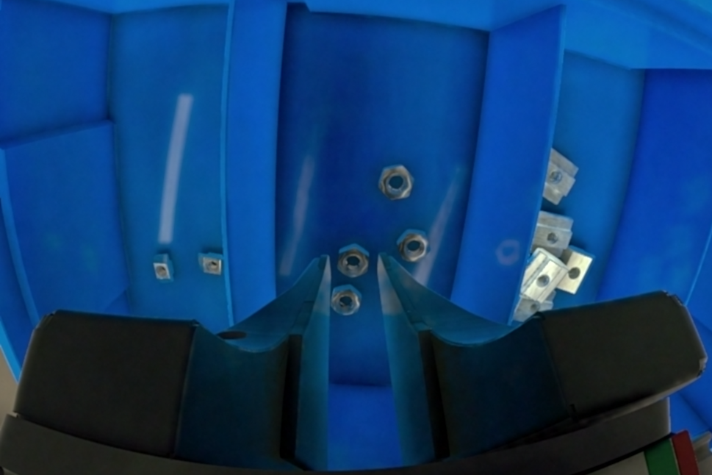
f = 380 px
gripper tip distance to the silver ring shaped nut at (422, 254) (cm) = 3.2
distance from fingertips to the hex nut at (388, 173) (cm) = 3.3
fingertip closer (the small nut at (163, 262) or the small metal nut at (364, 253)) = small metal nut
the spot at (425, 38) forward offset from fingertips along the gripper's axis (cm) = 5.7
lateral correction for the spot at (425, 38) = right
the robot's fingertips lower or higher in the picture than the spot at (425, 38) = lower
